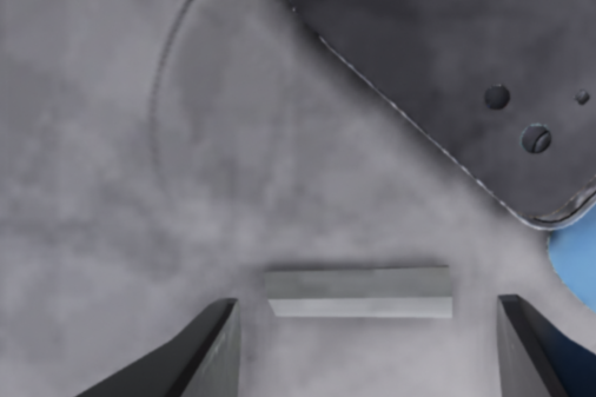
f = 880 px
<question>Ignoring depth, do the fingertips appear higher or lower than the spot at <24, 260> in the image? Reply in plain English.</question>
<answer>The fingertips are lower in the image.</answer>
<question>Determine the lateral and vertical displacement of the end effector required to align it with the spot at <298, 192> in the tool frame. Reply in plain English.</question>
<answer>The sideways and vertical offset from the gripper's axis to the spot at <298, 192> is 17 mm to the left and 35 mm up.</answer>
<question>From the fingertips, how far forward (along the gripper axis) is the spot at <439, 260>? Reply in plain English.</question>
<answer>9 mm from the fingertips.</answer>
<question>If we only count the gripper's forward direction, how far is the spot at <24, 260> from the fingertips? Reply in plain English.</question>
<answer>About 6 mm along the axis.</answer>
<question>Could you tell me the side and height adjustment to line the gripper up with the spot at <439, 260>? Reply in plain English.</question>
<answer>16 mm to the right and 19 mm up to line up with the spot at <439, 260>.</answer>
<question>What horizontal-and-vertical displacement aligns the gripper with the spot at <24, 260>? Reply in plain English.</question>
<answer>Needs 79 mm to the left and 19 mm up to point at the spot at <24, 260>.</answer>
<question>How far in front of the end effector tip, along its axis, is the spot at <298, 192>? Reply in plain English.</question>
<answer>Approx. 5 mm.</answer>
